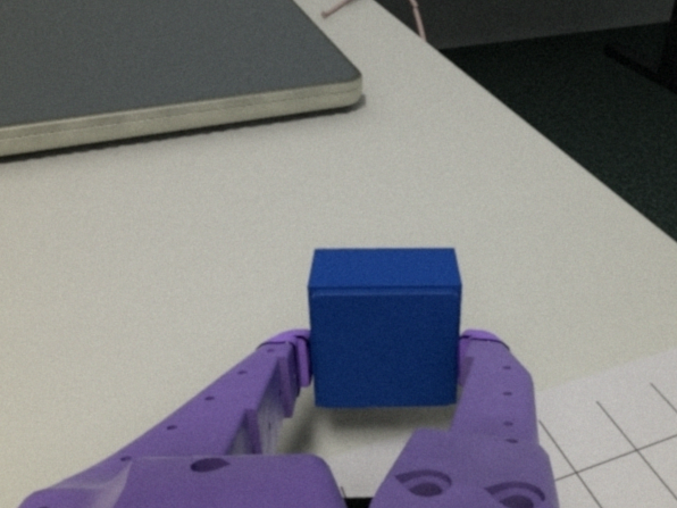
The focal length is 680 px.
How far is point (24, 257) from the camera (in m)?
0.22
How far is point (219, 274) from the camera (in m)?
0.21
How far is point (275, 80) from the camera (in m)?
0.30
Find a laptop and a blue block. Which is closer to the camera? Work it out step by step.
Laptop: pixel (145, 52), depth ≈ 32.4 cm
Blue block: pixel (385, 307), depth ≈ 13.7 cm
Compare the depths: 13.7 < 32.4
Closer: blue block
